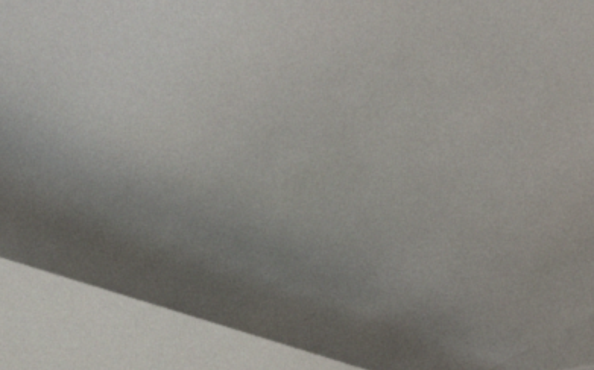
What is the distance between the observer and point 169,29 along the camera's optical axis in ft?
1.649

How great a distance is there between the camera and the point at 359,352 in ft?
3.138

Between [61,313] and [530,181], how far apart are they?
1.760ft

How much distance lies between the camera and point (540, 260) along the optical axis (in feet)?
2.753

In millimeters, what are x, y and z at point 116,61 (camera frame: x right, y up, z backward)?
(-155, 106, -516)

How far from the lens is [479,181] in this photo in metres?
0.703

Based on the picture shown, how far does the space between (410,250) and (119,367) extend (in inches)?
18.22

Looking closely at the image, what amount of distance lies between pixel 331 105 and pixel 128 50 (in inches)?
7.70

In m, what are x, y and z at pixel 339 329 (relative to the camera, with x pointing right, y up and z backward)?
(0.061, -0.211, -0.897)

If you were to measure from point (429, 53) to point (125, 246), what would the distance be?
390 millimetres

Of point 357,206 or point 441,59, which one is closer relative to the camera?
point 441,59

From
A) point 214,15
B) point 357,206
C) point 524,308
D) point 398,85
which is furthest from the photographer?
point 524,308

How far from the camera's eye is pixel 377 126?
2.028 ft

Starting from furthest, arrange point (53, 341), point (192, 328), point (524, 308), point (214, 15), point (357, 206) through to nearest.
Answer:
point (524, 308) > point (357, 206) > point (214, 15) > point (192, 328) > point (53, 341)

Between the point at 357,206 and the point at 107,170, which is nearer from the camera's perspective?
the point at 107,170

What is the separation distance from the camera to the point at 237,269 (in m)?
0.755

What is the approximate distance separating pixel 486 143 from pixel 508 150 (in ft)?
0.101

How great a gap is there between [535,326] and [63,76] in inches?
31.33

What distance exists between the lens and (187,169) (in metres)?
0.620

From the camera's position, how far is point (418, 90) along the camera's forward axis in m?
0.592

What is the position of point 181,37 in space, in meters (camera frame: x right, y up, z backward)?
(-0.097, 0.124, -0.509)

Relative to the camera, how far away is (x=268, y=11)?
19.90 inches

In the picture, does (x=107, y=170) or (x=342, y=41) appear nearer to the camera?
(x=342, y=41)
